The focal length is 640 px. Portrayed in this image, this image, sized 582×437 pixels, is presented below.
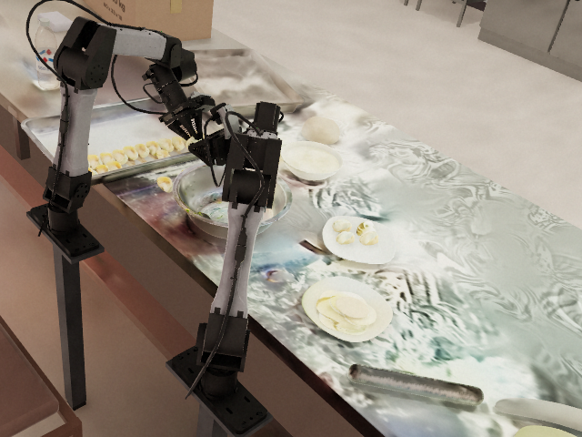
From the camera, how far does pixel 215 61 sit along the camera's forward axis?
2385 mm

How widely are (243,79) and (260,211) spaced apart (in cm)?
127.2

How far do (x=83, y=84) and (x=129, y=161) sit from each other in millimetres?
499

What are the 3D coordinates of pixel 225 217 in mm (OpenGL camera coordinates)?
(-163, 3, -1604)

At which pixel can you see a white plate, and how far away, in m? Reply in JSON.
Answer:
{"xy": [334, 284], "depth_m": 1.447}

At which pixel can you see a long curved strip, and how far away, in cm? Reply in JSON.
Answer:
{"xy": [576, 416], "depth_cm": 120.9}

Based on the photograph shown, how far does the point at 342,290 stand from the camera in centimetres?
144.2

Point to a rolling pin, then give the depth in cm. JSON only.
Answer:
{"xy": [356, 370], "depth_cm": 121.6}

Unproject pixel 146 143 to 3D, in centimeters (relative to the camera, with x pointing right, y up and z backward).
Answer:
(-40.8, 21.2, -180.4)

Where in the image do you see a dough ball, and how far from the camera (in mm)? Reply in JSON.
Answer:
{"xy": [322, 134], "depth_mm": 1991}

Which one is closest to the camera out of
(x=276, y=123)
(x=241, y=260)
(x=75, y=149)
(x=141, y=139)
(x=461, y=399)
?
(x=241, y=260)

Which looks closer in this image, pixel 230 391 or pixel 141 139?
pixel 230 391

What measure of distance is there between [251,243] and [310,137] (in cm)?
95.3

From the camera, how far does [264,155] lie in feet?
3.818

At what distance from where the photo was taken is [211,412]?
3.645 ft

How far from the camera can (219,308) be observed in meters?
1.083

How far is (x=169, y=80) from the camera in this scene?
1.508 m

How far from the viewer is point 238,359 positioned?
1.107 m

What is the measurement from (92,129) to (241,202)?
0.910 metres

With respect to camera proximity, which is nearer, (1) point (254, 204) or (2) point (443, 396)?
(1) point (254, 204)

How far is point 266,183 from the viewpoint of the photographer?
1118mm
